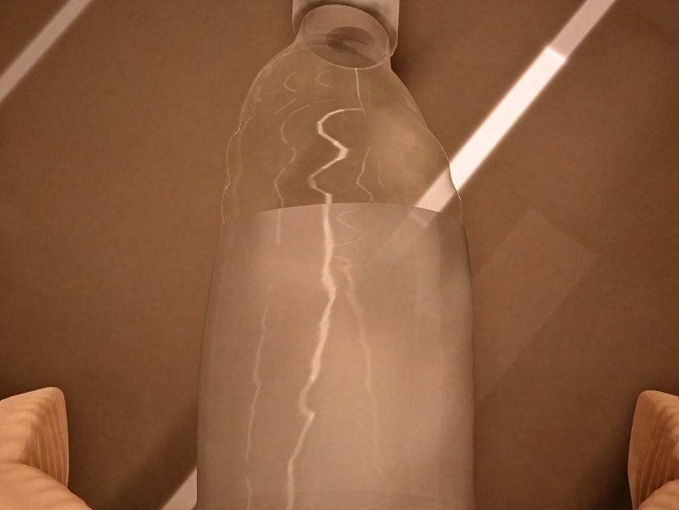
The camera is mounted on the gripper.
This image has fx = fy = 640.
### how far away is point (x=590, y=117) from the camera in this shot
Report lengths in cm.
~19.2 centimetres.

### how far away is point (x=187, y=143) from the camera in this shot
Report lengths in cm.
~21.1 centimetres.

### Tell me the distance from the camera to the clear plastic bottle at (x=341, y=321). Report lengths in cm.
~12.9 centimetres.

